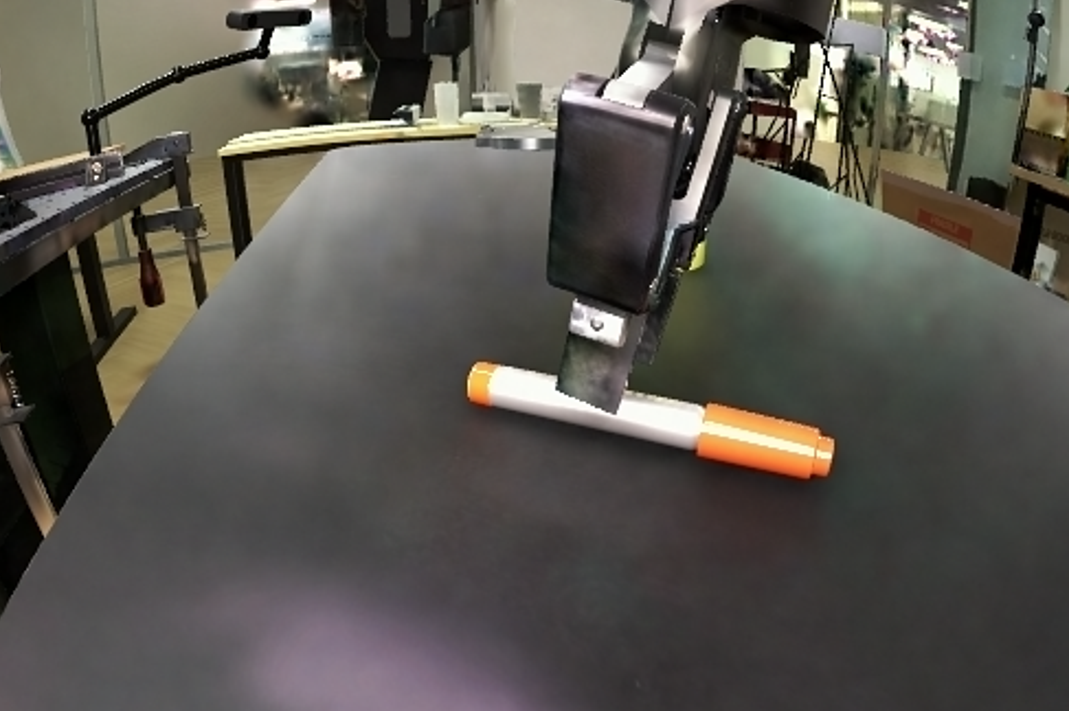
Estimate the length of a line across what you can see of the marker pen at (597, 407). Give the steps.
True size: about 9.0 cm
Edges: (467, 382), (699, 428)
Size in pixels = sqrt((699 - 467)^2 + (428 - 382)^2) = 237 px
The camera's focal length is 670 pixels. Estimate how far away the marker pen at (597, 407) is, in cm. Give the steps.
Depth = focal length * true size / size in pixels = 670 * 9.0 / 237 = 25.4 cm
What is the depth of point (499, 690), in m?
0.148
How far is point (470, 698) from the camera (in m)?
0.146
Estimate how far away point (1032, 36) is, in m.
0.968
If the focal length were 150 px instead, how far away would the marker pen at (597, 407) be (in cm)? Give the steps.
Depth = focal length * true size / size in pixels = 150 * 9.0 / 237 = 5.7 cm
